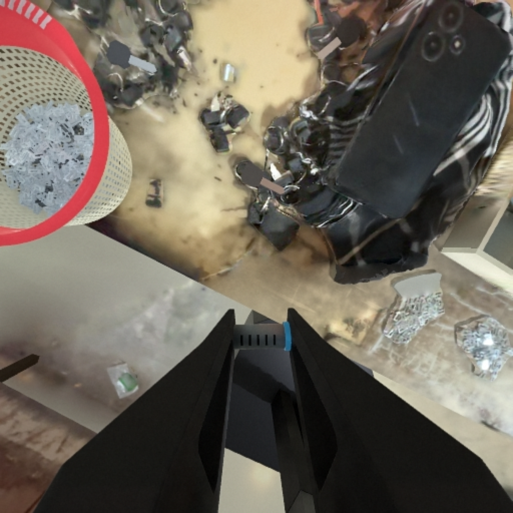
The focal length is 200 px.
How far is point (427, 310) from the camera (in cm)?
21.5
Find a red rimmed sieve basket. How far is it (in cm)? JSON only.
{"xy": [57, 45], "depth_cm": 12.6}
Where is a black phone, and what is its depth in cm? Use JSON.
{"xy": [457, 57], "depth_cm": 16.1}
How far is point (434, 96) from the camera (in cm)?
16.5
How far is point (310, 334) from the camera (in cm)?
7.6
